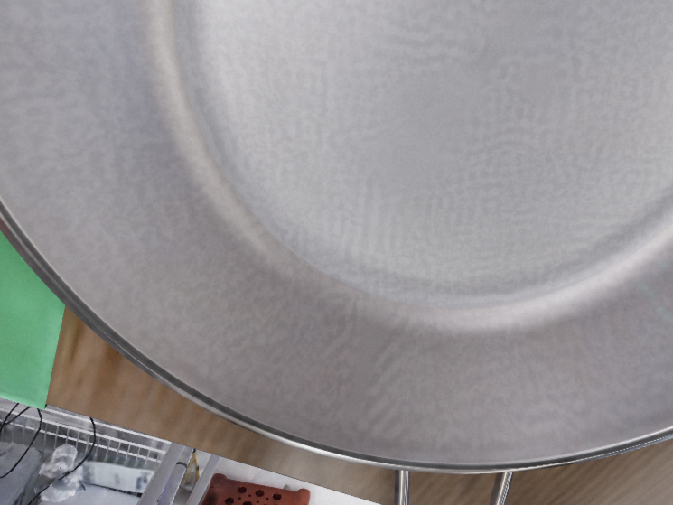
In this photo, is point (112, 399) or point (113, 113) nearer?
point (113, 113)

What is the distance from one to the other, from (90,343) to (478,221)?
0.284 ft

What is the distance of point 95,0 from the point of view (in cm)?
6.9

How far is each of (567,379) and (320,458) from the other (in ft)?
0.224

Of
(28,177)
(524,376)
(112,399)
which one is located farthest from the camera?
(112,399)

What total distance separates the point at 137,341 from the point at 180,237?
0.018m

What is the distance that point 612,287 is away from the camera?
8.9 centimetres

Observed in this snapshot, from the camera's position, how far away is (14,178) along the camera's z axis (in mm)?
68

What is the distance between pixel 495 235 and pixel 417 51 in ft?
0.114

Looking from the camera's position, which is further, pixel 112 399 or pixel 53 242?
pixel 112 399

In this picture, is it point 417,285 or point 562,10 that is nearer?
point 562,10

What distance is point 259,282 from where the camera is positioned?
0.090m

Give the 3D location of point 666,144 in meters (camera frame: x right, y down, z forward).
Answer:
(0.055, -0.018, 0.078)

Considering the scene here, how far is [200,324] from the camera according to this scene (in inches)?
3.29

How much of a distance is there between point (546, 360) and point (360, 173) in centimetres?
5.0

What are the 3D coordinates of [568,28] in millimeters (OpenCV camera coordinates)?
(35, -33, 72)

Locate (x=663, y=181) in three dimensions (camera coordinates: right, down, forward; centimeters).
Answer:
(5.7, -1.2, 8.1)

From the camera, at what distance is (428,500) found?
0.132m

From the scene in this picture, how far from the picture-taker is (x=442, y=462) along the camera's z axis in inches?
3.41

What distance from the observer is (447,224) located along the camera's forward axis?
3.49 inches

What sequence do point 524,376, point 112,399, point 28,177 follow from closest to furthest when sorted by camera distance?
point 28,177, point 524,376, point 112,399

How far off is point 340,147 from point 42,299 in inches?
2.77

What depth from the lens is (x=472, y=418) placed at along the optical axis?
8.9 centimetres
